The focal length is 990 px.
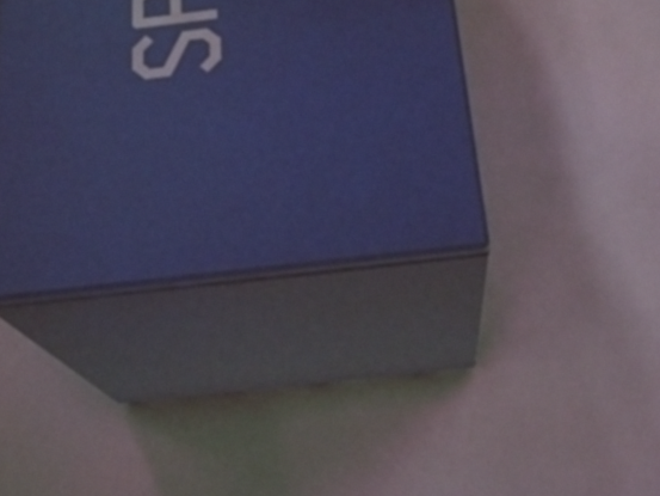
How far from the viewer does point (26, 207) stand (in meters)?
0.169

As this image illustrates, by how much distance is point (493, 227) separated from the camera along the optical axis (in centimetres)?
24.2

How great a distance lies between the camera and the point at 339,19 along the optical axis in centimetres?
17.6

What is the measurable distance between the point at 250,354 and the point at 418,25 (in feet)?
0.245

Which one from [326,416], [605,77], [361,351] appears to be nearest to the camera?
[361,351]

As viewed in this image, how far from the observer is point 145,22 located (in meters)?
0.180

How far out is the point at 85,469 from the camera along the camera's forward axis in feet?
0.759

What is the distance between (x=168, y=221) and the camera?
0.541ft

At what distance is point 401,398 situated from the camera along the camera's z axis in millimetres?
229

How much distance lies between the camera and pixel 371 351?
20.9cm

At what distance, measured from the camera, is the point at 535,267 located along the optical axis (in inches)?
9.35

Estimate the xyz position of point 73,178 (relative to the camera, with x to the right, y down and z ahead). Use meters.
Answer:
(-0.044, -0.012, 0.170)

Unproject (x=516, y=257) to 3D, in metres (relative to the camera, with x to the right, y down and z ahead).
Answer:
(0.045, 0.002, 0.239)

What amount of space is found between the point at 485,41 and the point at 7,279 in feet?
0.485

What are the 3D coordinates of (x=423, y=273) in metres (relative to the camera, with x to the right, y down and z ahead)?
(0.016, 0.004, 0.167)

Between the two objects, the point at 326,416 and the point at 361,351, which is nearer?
the point at 361,351

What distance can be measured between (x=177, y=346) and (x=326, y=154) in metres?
0.053

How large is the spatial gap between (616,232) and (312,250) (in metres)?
0.106

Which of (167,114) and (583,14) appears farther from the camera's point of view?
(583,14)

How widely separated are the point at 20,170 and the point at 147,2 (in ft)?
0.126

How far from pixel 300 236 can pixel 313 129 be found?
19 mm

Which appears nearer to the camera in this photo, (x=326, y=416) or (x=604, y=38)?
(x=326, y=416)

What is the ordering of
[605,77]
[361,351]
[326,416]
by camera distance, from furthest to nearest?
[605,77], [326,416], [361,351]
